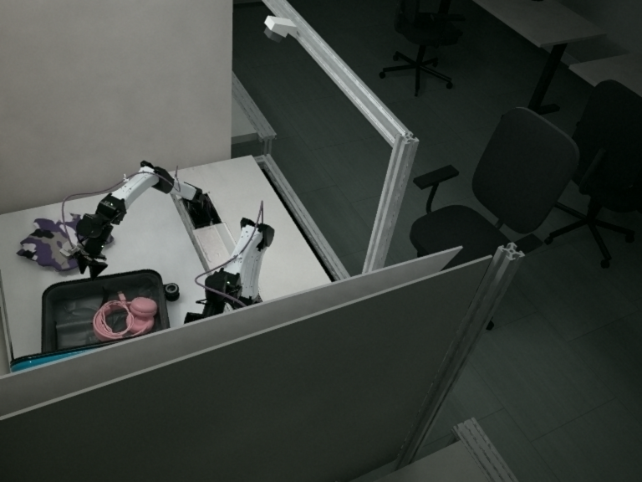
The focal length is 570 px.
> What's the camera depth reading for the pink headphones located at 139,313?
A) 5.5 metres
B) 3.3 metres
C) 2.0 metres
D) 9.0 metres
C) 2.0 metres
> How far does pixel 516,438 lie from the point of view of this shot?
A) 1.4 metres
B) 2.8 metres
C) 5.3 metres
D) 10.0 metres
B) 2.8 metres
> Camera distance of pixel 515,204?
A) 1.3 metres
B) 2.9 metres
B) 2.9 metres
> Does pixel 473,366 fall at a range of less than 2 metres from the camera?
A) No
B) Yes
A) No
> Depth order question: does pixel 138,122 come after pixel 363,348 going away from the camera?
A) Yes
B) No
A) Yes
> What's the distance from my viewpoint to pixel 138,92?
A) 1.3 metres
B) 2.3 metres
B) 2.3 metres
